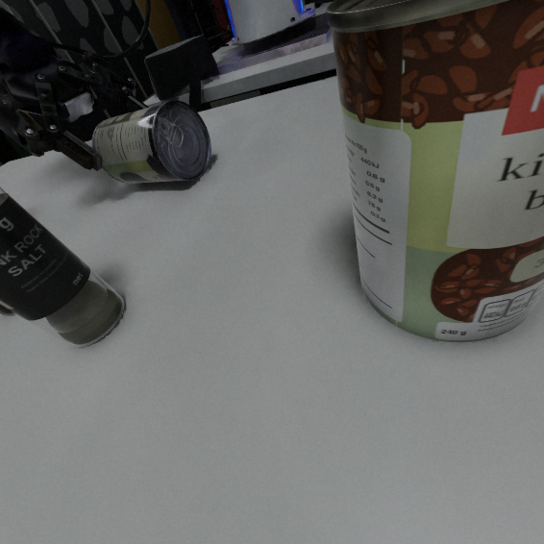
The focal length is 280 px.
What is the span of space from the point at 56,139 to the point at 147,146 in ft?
0.305

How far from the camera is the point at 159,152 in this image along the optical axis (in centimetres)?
25.6

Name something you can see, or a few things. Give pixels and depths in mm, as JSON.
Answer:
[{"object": "black case", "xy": [174, 59], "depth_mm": 532}, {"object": "can", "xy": [122, 148], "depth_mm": 278}]

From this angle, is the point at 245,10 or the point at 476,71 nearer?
the point at 476,71

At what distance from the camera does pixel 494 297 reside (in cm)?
9.1

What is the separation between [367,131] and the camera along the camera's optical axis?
7.3cm

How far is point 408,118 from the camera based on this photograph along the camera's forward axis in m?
0.062

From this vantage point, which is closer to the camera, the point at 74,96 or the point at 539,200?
the point at 539,200

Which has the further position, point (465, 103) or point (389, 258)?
point (389, 258)

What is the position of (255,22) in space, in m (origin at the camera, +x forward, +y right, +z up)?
(0.523, -0.032, 0.478)

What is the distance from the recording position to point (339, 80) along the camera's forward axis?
0.076 meters

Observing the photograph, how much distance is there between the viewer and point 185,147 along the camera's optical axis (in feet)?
0.937

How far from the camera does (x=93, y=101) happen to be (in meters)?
0.315

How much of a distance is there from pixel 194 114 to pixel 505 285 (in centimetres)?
30.7

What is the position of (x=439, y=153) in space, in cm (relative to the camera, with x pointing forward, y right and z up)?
(6.3, 3.8, 2.7)

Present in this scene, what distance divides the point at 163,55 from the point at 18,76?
13.29 inches

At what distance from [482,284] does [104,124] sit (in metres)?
0.362

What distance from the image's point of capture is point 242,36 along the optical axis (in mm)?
554
